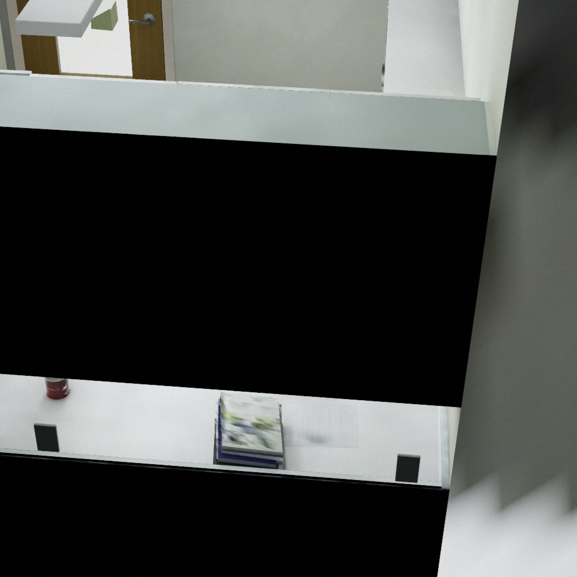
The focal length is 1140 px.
- spatial distance the thin book at (243, 428) to the magazine at (253, 462) (meters): 0.14
- point (47, 284) camera depth (meters): 3.46
- the thin book at (243, 428) distance from viewpoint (meters): 3.98
- point (399, 304) / point (94, 291) distance (meters): 0.92
- the magazine at (253, 462) range from camera (meters): 3.89
- real distance point (47, 284) to point (103, 312) (meters): 0.19
- point (94, 291) depth value (meters): 3.46
- distance between point (103, 161) and point (184, 251) (meters): 0.36
